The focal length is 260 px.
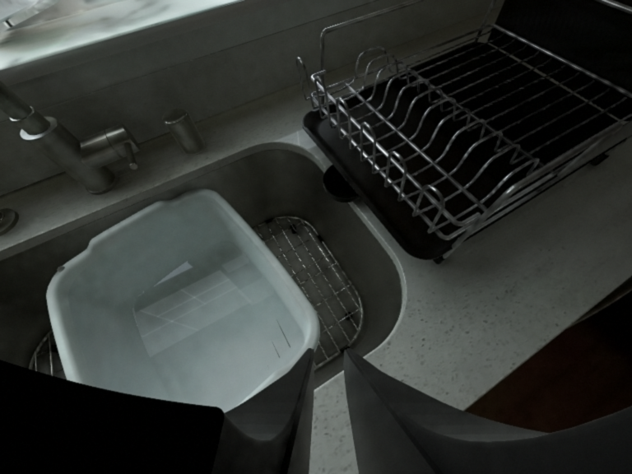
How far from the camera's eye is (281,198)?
2.030 feet

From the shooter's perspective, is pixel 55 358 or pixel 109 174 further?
pixel 55 358

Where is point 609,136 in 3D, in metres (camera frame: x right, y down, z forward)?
(0.296, -0.102, 0.258)

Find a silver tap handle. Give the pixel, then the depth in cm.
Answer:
(116, 136), 39.8 cm

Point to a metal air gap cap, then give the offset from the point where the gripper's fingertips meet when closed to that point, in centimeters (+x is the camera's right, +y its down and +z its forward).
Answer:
[182,127], offset (-23.1, -23.6, 31.6)

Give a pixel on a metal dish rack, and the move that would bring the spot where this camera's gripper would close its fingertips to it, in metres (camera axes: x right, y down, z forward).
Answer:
(620,132), offset (0.325, -0.167, 0.164)

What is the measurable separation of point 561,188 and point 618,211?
0.079 meters

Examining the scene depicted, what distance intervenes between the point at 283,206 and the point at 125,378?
1.454 ft

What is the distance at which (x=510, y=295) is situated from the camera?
13.23 inches

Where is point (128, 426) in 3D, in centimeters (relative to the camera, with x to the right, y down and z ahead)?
(-1.3, 1.3, 1.7)

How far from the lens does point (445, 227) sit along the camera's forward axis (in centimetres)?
33.6

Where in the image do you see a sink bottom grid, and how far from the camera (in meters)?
(292, 227), 0.648 meters

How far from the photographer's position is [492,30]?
0.495 meters

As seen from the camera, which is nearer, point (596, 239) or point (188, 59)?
point (596, 239)

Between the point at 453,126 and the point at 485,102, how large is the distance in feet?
0.289

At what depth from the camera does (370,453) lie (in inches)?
2.61

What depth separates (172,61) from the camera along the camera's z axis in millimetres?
426

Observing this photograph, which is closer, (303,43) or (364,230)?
(364,230)

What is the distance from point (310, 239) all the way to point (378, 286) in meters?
0.226

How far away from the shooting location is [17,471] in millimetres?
21

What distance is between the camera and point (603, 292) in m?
0.334
